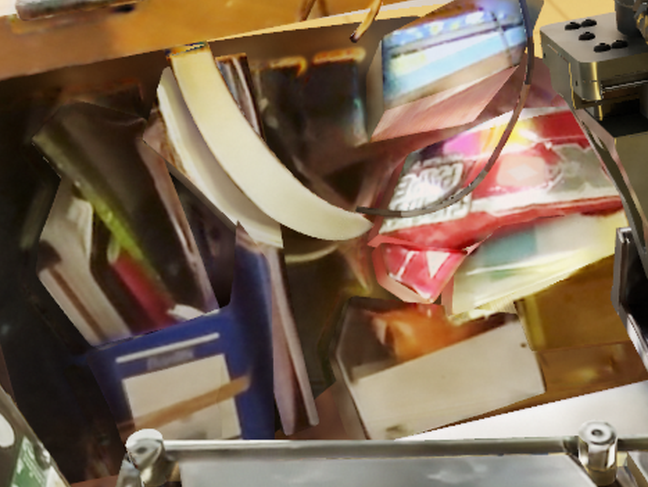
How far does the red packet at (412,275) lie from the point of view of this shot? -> 91.6 centimetres
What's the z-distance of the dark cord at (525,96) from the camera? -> 79.7 centimetres
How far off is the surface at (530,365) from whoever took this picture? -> 93.9 centimetres
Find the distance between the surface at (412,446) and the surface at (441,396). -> 59.1 centimetres
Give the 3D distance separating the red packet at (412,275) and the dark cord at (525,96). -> 18.5 centimetres
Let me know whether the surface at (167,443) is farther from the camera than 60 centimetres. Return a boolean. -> false
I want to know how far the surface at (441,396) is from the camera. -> 95.4 centimetres
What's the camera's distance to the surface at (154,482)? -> 37.3 centimetres
